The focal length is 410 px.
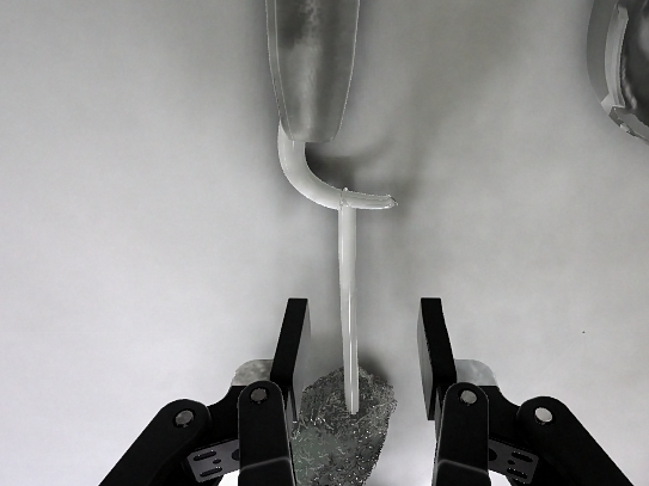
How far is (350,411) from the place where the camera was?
0.203 metres

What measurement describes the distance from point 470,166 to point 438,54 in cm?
4.5

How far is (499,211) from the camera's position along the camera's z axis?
169 millimetres

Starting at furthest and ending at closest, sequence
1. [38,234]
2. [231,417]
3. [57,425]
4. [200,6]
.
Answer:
[57,425]
[38,234]
[200,6]
[231,417]

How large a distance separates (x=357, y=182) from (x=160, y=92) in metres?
0.079

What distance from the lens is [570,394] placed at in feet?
0.773

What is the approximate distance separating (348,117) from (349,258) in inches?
2.17

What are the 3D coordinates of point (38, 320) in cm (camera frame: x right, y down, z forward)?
(-14.3, 3.9, 22.2)

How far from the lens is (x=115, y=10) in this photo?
138mm

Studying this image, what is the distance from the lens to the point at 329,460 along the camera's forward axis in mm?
198

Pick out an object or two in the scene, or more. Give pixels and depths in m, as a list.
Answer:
- grey brush [336, 453]: 0.200 m

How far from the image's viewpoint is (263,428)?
0.104 meters

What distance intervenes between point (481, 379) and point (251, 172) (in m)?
0.113

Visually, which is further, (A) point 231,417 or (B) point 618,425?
(B) point 618,425

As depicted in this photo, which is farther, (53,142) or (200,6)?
(53,142)

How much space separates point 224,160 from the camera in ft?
0.541

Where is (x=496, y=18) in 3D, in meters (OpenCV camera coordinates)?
(0.057, -0.074, 0.129)

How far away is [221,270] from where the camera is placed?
197 mm
